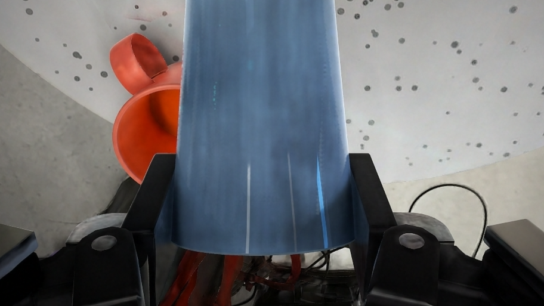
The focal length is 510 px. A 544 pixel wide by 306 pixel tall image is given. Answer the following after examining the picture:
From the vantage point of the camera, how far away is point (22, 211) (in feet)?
3.34

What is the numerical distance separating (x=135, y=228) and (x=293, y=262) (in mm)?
982

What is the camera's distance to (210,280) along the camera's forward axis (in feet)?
2.80

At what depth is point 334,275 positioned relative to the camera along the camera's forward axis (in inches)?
43.78

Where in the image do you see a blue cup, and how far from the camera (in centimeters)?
[265,104], 11.2 centimeters

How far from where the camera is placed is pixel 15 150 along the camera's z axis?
36.96 inches

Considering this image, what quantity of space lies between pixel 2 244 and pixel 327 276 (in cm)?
107.8

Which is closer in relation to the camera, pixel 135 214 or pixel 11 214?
pixel 135 214

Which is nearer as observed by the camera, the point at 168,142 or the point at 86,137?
the point at 168,142

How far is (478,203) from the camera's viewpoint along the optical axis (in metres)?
1.02

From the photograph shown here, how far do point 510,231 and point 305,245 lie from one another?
4.2cm

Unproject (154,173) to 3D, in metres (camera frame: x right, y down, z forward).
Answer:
(-0.029, 0.005, 0.127)

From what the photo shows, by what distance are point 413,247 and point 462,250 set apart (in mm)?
1085

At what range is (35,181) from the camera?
38.47 inches

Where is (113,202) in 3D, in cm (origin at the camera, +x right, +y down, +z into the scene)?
(-29.7, 9.2, 95.1)

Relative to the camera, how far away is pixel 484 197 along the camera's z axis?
1013 mm

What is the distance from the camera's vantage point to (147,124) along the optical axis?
0.25 metres

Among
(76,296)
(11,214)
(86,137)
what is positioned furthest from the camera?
(11,214)
